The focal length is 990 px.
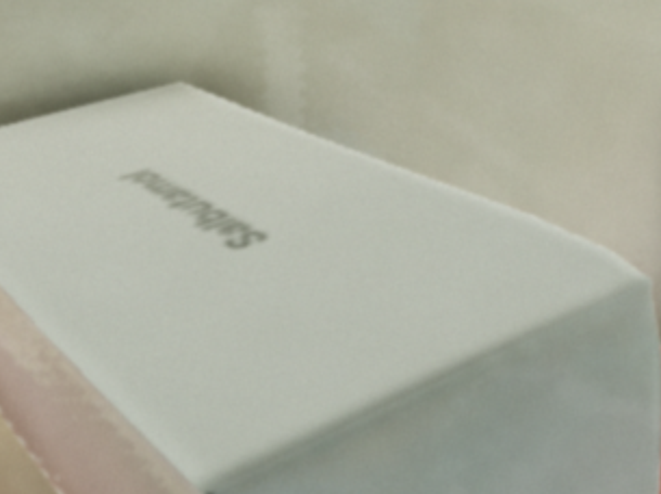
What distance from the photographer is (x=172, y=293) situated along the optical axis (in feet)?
0.38

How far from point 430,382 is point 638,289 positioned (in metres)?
0.03

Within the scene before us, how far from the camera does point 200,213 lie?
13.7 centimetres

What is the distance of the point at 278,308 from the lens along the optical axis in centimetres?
10.9

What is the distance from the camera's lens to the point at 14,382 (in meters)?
0.14

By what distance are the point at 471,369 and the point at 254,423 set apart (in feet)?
0.07

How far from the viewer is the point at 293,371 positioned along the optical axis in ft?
0.31

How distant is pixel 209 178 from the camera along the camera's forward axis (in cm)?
15.0

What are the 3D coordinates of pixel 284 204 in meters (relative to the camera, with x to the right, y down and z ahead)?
(-0.006, -0.006, 0.136)

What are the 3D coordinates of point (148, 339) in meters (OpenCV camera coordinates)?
(-0.019, 0.010, 0.105)

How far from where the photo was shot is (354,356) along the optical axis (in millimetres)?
97

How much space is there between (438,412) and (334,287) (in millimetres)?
25

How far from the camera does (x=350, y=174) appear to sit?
0.471 feet

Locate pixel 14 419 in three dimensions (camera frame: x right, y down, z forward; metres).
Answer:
(-0.046, 0.026, 0.151)

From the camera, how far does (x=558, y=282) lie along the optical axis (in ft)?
0.34
